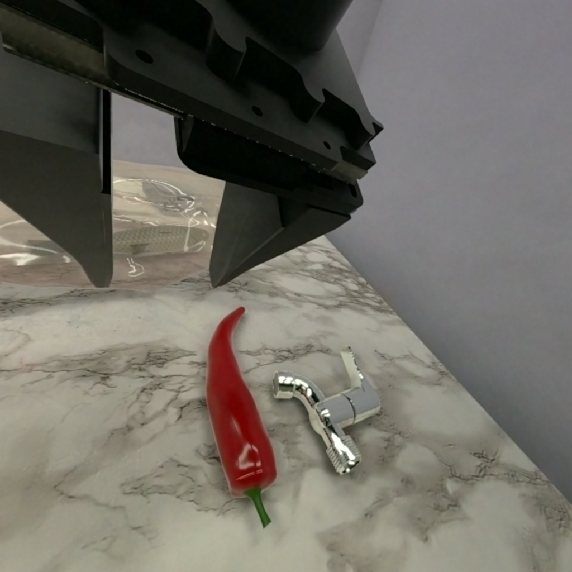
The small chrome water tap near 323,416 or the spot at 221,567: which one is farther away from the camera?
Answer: The small chrome water tap near 323,416
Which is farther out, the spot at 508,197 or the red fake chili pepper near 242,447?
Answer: The spot at 508,197
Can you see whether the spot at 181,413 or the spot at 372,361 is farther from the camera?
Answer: The spot at 372,361
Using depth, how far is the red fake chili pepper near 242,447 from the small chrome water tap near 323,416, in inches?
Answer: ~2.6 in
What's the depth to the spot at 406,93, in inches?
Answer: ~17.3 in
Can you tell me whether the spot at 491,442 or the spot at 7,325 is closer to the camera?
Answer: The spot at 7,325
